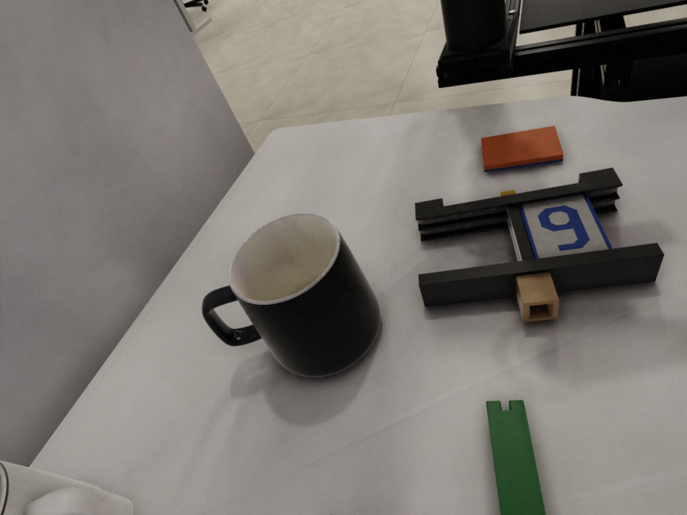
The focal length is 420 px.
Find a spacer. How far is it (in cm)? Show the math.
Pixel: (516, 494)
Endpoints: (493, 460), (534, 455)
Size in pixels = √((534 - 493)² + (460 - 455)²) = 41 px
Physical size ≈ 2.1 cm
Depth = focal length × physical size / size in pixels = 420 × 2.1 / 41 = 21.5 cm
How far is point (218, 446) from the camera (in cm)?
30.2
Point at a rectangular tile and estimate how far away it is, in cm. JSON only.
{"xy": [516, 156], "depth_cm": 40.4}
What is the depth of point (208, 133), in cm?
58.3
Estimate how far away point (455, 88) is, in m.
1.944
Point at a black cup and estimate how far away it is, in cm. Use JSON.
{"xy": [313, 302], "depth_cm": 26.1}
